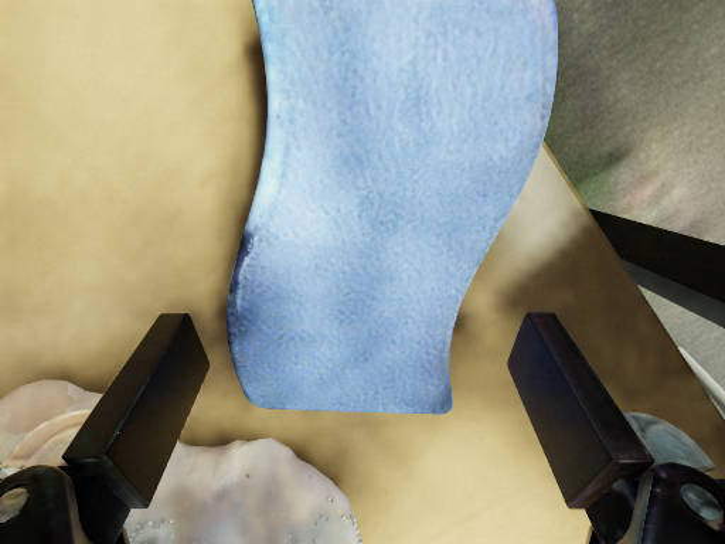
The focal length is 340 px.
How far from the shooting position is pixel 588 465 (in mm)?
63

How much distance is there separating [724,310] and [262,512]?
0.411 m

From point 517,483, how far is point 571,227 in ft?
0.354

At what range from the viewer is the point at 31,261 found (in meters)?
0.106

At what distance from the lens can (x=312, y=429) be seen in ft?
0.426

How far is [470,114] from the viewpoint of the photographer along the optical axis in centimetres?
7.3

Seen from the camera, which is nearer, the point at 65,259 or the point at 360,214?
the point at 360,214

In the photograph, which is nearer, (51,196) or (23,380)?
(51,196)

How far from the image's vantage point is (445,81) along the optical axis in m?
0.071

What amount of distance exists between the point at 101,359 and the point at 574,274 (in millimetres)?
161

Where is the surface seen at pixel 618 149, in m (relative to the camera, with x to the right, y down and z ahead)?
(0.603, -0.289, 0.803)

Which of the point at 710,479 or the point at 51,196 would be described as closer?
the point at 710,479

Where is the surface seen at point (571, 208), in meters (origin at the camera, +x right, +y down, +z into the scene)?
(0.062, -0.019, 0.102)

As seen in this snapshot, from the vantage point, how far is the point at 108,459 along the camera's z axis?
58mm

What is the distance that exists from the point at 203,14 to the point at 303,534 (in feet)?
0.488

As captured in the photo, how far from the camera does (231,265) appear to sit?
107mm

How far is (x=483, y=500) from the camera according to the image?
0.473ft
